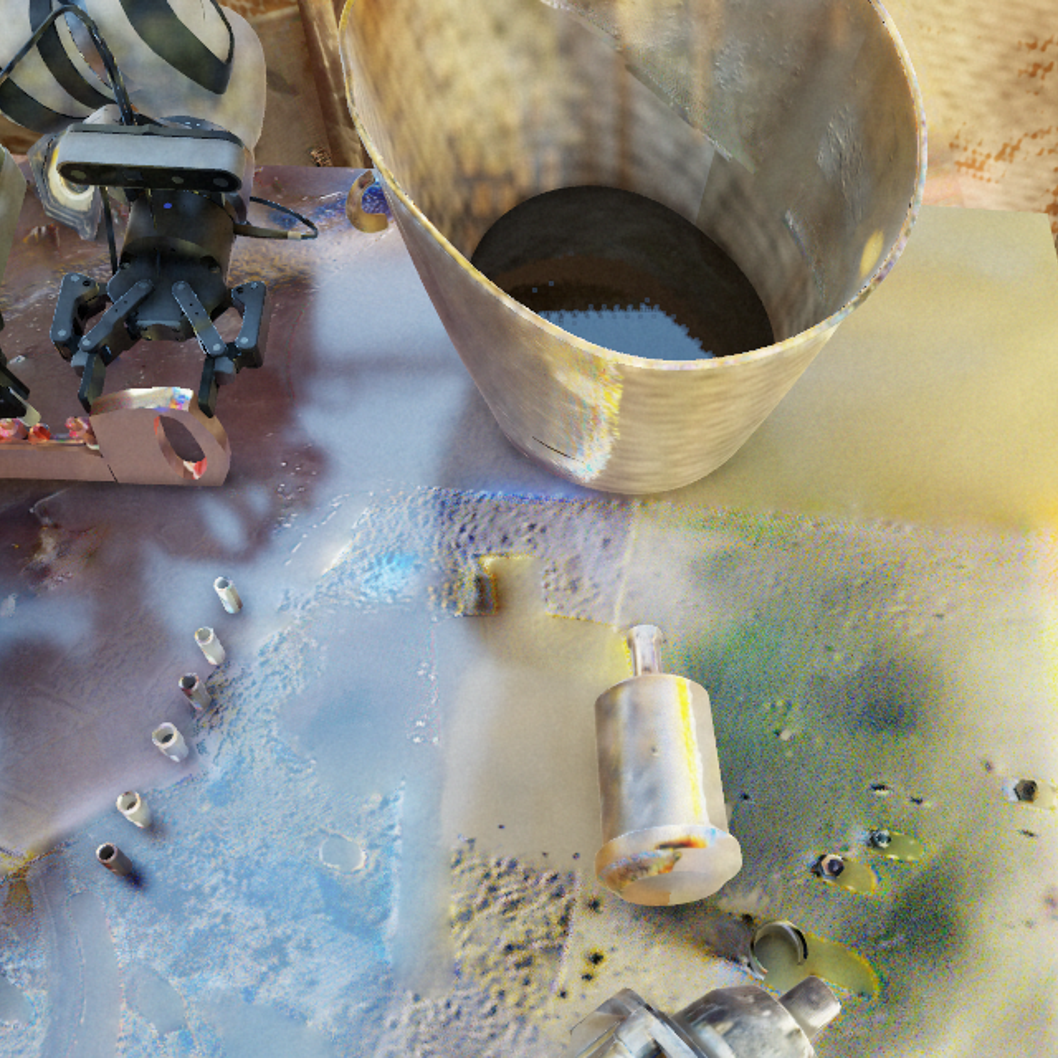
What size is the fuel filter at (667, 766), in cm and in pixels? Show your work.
True size: about 13.8 cm
Endpoints: (667, 674), (667, 905)
Apparent size = 905 - 674 = 231 px
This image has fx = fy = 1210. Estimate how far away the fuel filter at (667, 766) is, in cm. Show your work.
Depth = focal length * true size / apparent size = 1210 * 13.8 / 231 = 72.3 cm
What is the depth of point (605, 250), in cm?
96.8
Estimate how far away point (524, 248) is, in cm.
96.7
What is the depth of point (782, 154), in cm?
89.5
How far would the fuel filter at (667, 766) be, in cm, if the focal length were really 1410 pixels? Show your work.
Depth = focal length * true size / apparent size = 1410 * 13.8 / 231 = 84.2 cm
